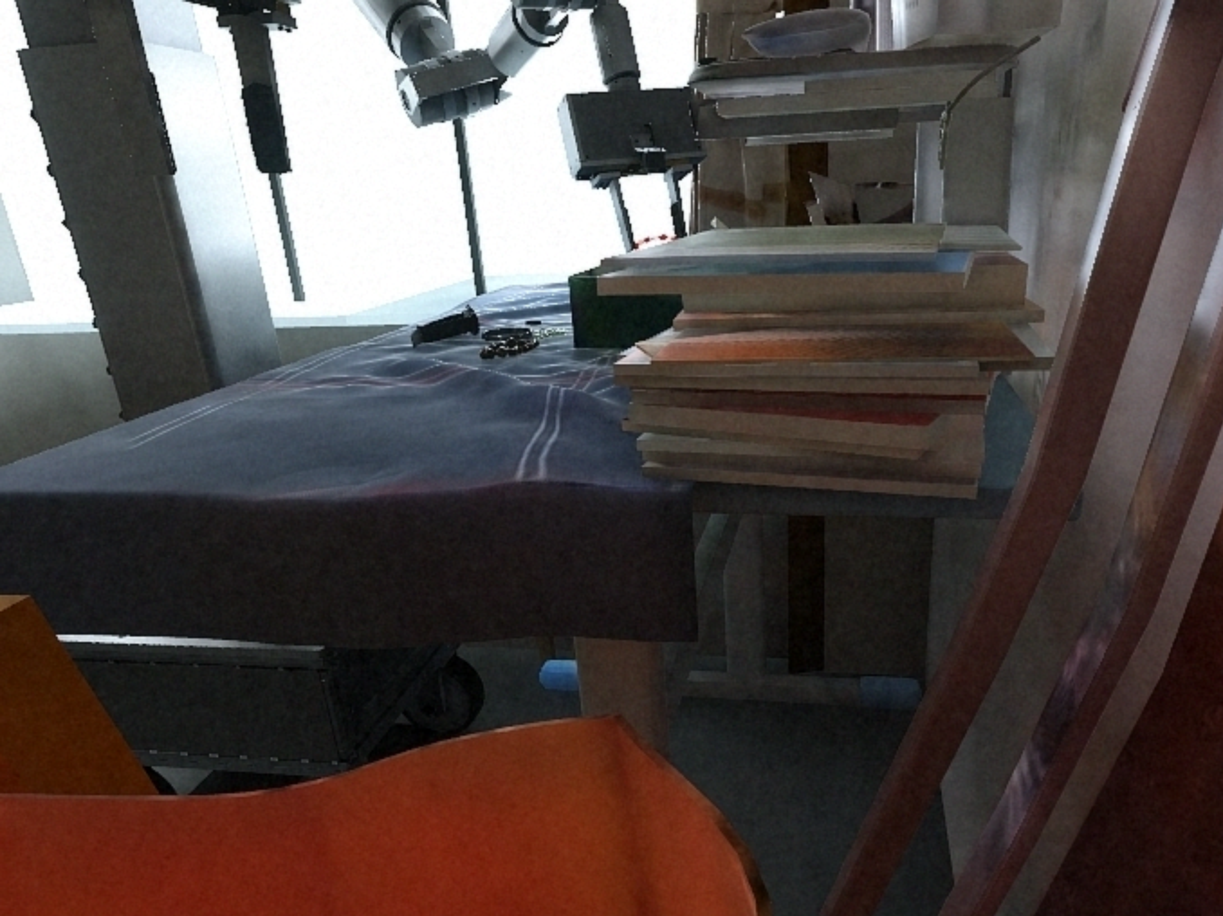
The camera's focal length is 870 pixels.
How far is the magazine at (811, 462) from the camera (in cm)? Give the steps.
Actual size ≈ 19.5 cm
Opposite edges: (642, 455), (981, 471)
Size in the image = √((981 − 642)² + (471 − 455)²) = 339 px
Distance = focal length × actual size ÷ size in the image = 870 × 19.5 ÷ 339 = 50.0 cm
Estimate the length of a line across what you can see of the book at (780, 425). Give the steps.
Actual size ≈ 18.4 cm
Opposite edges: (628, 420), (943, 432)
Size in the image = √((943 − 628)² + (432 − 420)²) = 315 px
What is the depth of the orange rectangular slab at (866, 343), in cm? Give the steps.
Actual size ≈ 21.8 cm
Opposite edges: (638, 348), (1022, 340)
Size in the image = √((1022 − 638)² + (348 − 340)²) = 384 px
Distance = focal length × actual size ÷ size in the image = 870 × 21.8 ÷ 384 = 49.4 cm
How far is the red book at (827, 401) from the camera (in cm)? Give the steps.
Actual size ≈ 20.1 cm
Opposite edges: (631, 398), (988, 405)
Size in the image = √((988 − 631)² + (405 − 398)²) = 357 px
Distance = focal length × actual size ÷ size in the image = 870 × 20.1 ÷ 357 = 49.0 cm
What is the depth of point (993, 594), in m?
0.458
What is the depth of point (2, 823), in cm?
22.1
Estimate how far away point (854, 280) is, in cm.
45.1
